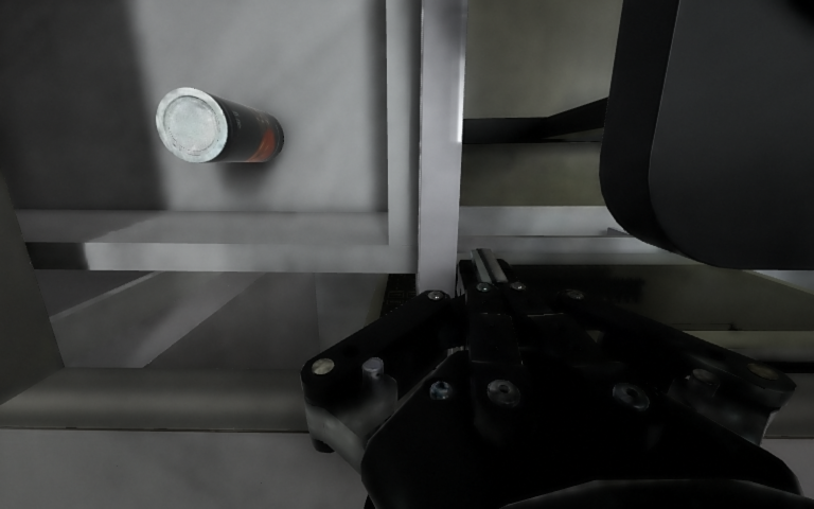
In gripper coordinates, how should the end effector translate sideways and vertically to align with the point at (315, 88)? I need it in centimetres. Move 11.5 centimetres to the left and 8.6 centimetres up.
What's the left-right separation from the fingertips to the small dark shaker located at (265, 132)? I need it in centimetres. 14.2 centimetres to the left, more or less.
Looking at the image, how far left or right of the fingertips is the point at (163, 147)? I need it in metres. Close to 0.247 metres to the left.
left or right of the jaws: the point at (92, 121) The point at (92, 121)? left.
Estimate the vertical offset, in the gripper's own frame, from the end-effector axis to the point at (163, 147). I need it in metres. Move the gripper 0.041 metres up.
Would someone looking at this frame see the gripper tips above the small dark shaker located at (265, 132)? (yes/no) No.
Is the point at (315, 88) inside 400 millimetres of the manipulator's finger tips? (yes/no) yes
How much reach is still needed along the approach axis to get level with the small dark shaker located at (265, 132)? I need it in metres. Close to 0.101 metres.
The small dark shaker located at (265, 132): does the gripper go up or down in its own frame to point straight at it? You'd move up.
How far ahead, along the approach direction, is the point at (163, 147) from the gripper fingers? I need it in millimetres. 136 millimetres ahead.
